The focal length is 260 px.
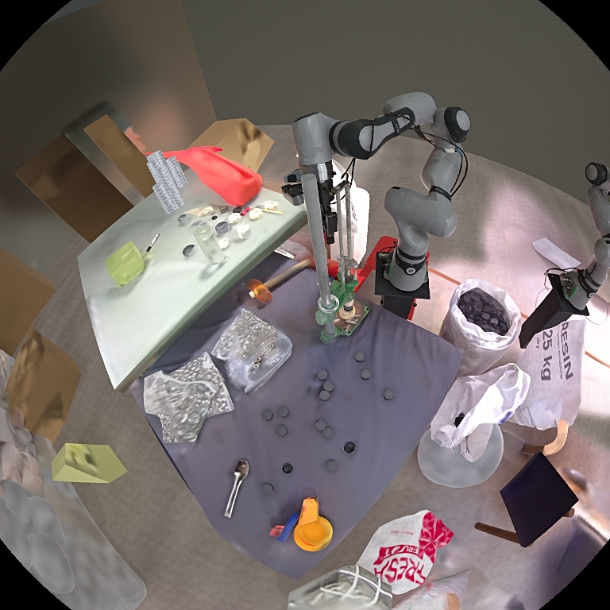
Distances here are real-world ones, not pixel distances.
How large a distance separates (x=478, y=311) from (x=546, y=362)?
1.381 ft

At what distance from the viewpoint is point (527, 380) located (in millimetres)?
621

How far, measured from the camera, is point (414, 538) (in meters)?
0.65

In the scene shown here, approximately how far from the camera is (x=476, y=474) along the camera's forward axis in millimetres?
704

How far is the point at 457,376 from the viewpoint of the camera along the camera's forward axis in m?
1.13

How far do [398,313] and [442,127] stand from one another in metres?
0.84

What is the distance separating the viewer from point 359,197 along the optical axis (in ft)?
4.52

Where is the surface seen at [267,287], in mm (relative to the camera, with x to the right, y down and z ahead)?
(-156, -71, 1087)

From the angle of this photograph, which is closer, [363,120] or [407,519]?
[363,120]

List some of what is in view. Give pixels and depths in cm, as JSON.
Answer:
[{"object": "clear plastic bag", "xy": [179, 408], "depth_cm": 80.0}, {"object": "white sack", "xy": [470, 420], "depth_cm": 61.0}, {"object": "green apparatus", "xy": [337, 322], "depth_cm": 97.0}, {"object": "tall translucent container", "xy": [214, 251], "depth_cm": 95.5}]

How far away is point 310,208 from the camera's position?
49.4 cm

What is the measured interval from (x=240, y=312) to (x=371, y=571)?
116.0cm

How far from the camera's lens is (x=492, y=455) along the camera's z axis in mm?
726

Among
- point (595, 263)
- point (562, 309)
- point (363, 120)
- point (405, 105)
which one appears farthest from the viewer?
point (562, 309)

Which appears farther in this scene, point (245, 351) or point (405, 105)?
point (245, 351)

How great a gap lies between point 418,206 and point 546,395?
39.29 inches

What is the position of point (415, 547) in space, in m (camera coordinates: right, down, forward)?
(0.401, 0.878, 0.610)

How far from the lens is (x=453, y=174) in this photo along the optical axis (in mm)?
679
